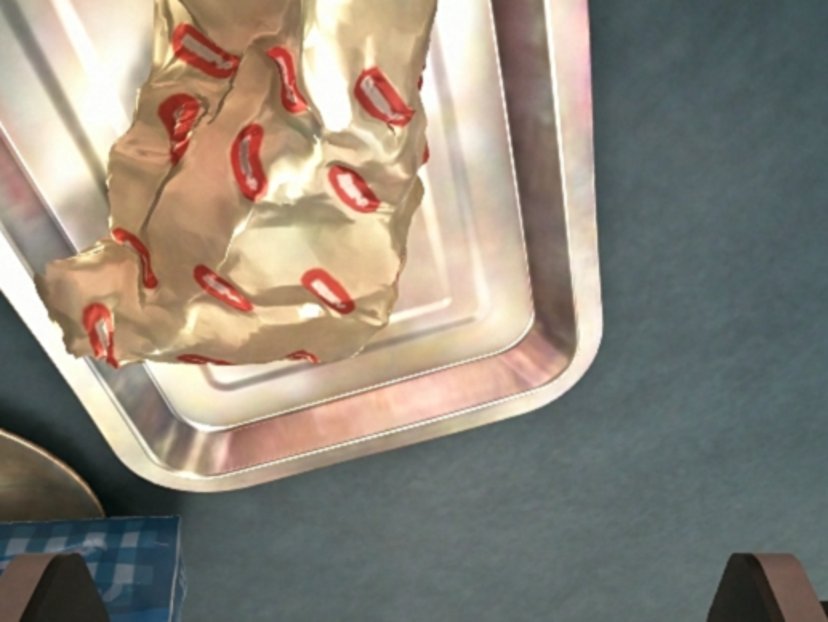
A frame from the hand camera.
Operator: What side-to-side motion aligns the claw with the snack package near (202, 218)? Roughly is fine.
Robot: 5cm to the left.
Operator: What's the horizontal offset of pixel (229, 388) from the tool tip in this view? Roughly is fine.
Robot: 7cm to the left.
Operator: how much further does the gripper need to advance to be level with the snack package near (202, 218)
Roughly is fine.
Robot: Around 10cm.
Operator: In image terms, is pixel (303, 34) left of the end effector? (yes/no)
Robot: Yes.
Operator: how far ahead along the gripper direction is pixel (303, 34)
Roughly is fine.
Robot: Around 10cm.
